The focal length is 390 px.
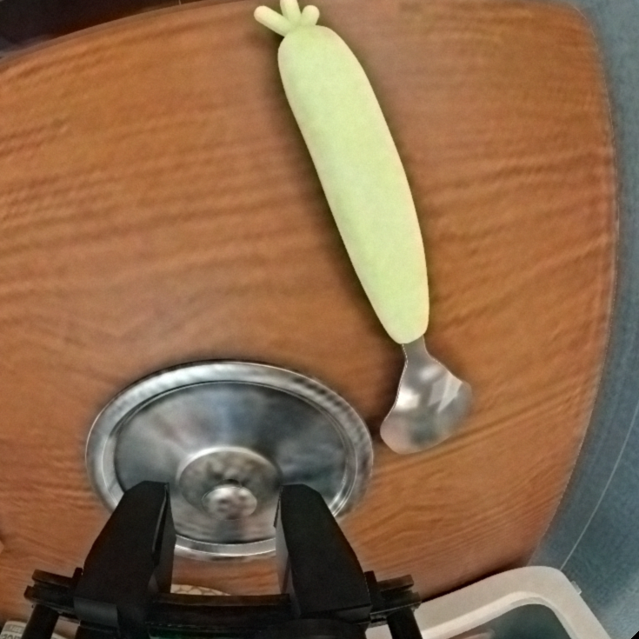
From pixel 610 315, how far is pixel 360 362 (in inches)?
4.93

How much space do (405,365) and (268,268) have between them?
5.0 centimetres

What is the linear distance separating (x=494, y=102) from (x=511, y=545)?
236mm

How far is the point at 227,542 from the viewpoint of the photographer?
14.2 centimetres

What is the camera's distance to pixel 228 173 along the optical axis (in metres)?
0.095

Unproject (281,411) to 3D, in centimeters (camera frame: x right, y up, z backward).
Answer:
(-1.1, -2.9, -12.1)

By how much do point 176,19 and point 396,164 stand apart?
0.071 metres

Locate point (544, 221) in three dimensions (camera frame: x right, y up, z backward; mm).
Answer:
(82, 30, -122)

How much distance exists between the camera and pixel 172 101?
0.084 meters

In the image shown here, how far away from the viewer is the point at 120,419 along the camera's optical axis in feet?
0.356

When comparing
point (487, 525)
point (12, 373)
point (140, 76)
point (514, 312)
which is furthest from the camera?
point (487, 525)

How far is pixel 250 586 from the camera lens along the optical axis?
0.161m

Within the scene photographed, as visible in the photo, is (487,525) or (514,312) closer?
(514,312)

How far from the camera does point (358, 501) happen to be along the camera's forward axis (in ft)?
0.460

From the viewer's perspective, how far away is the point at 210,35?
0.080 meters

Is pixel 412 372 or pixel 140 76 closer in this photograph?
pixel 140 76

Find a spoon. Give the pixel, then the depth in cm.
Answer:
(356, 114), 7.9 cm

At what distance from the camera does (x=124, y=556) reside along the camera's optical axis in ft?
0.258
